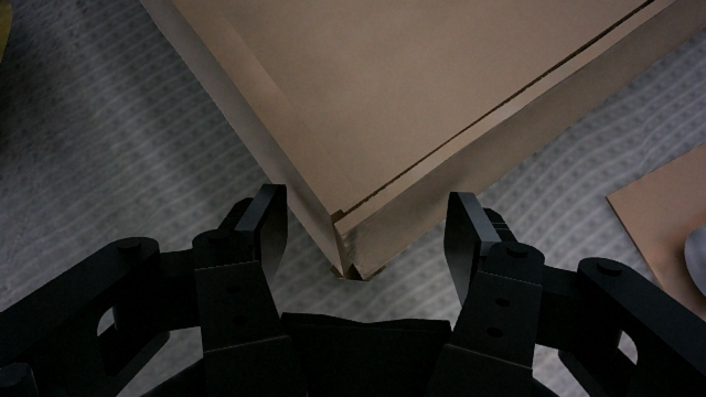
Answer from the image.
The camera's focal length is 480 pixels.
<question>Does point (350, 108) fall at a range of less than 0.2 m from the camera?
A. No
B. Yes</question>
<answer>B. Yes</answer>
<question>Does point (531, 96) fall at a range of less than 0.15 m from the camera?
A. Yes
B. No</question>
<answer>A. Yes</answer>
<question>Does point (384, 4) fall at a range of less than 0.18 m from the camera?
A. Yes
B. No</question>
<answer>A. Yes</answer>
